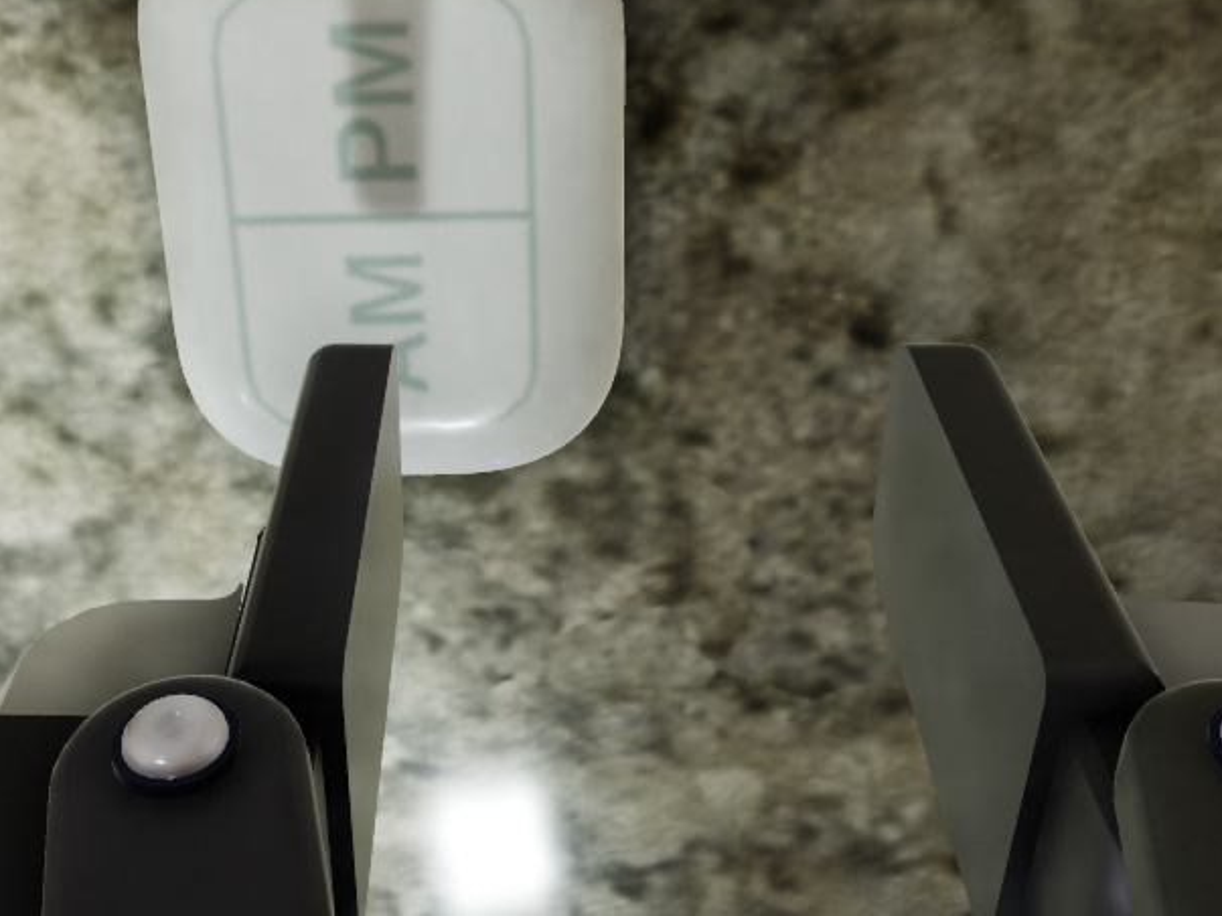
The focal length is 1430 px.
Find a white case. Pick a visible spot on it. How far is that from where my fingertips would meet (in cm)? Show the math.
Where the fingertips would meet: at (646, 446), depth ≈ 11.3 cm
White case: at (459, 144), depth ≈ 12.6 cm
Ahead = object depth − fingertip depth = 12.6 − 11.3 = 1.3 cm
Right of the fingertips ≈ -1.5 cm
Down from the fingertips ≈ -2.6 cm
Distance = √(ahead² + right² + down²) = √(1.3² + (-1.5)² + (-2.6)²) = 3.3 cm
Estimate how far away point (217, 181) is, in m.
0.128
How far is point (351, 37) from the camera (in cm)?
12.3
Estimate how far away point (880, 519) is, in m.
0.113
